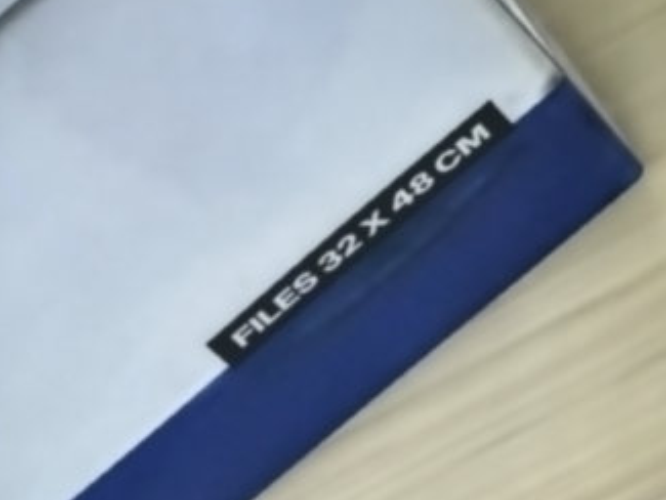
From where this photo was taken, how far away is the spot at pixel (x=246, y=171) in m? Leave out the unit. 1.37
So is the spot at pixel (x=287, y=427) further from the camera than 0.72 m, would you say? True or false? true
If I'm looking through this camera, how far away is the spot at pixel (x=105, y=107) in m? Leave out the unit. 1.33
How far into the scene is the spot at pixel (x=261, y=39), counting from the camera in m? Leave out the unit. 1.34
From where this photo was taken, how far away is the spot at pixel (x=322, y=294) in m? Leave out the unit. 1.42
